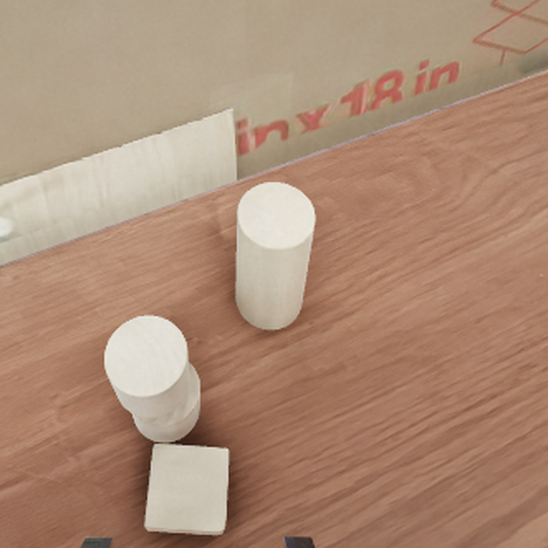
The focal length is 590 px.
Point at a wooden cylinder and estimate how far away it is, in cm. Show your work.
Pixel: (136, 365)
Endpoints: (147, 316), (147, 416)
Apparent size = 416 - 316 = 100 px
Actual size: about 3.7 cm
Distance = focal length * actual size / apparent size = 590 * 3.7 / 100 = 21.8 cm
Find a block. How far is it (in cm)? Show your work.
Pixel: (182, 502)
Endpoints: (149, 487), (226, 491)
Apparent size = sqrt((226 - 149)^2 + (491 - 487)^2) = 77 px
Actual size: about 2.9 cm
Distance = focal length * actual size / apparent size = 590 * 2.9 / 77 = 22.2 cm
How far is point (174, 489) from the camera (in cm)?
22.1
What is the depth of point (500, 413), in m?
0.254
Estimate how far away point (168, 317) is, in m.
0.273
